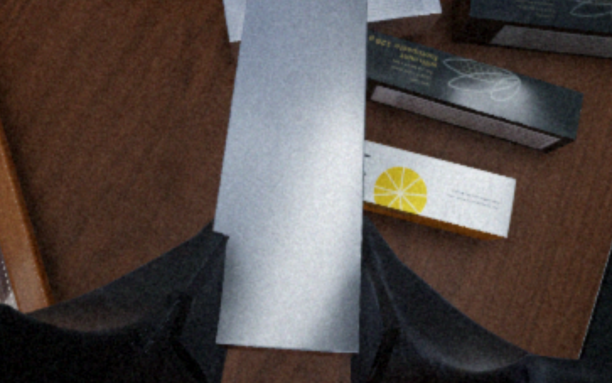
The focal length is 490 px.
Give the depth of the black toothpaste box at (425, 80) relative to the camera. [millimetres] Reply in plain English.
The camera is 350 mm from the black toothpaste box at (425, 80).
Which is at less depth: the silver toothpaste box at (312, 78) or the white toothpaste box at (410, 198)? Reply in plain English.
The silver toothpaste box.
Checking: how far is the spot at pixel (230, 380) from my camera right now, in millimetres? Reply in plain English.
Estimated at 359 mm.
